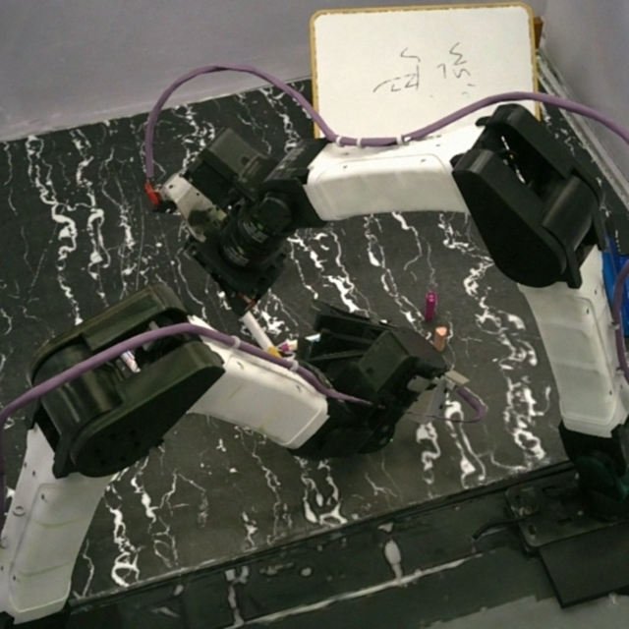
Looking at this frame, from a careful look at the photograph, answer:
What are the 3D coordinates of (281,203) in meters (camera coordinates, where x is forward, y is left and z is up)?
(0.994, 0.030, 0.102)

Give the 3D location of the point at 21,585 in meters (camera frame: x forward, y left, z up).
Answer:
(0.869, 0.237, -0.219)

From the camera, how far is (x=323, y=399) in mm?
925

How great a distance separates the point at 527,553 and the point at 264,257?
0.41 m

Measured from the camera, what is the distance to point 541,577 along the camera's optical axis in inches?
42.65

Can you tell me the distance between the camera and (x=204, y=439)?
1.19 metres

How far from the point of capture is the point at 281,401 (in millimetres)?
887

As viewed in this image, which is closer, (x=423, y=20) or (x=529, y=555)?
(x=529, y=555)

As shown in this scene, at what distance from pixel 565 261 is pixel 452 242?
0.52 metres

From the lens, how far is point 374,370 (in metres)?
0.98

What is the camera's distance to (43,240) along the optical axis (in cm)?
138.1

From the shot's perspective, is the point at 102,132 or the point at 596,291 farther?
the point at 102,132

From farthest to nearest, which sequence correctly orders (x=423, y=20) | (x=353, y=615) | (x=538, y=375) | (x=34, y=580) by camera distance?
(x=423, y=20)
(x=538, y=375)
(x=353, y=615)
(x=34, y=580)

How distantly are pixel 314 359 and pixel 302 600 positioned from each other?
0.25 meters

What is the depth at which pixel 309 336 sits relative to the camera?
127.8 centimetres

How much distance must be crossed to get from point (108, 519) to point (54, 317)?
0.29 m

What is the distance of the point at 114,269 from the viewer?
134.8 centimetres
